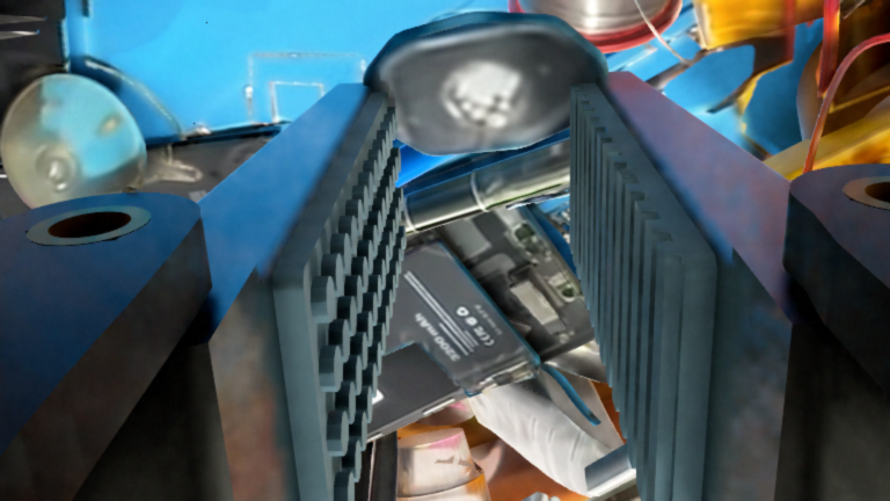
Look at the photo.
Question: How far does the arm still need to advance before the fingertips are even with the gray screwdriver near 421,207?
Answer: Approximately 5.4 in

Question: side-to-side offset of the gray screwdriver near 421,207 from fingertips
Answer: Left 0.6 in

Question: Robot, how far up or down in your own frame do you need to shift to line up with the gray screwdriver near 421,207?
Answer: Down 2.0 in

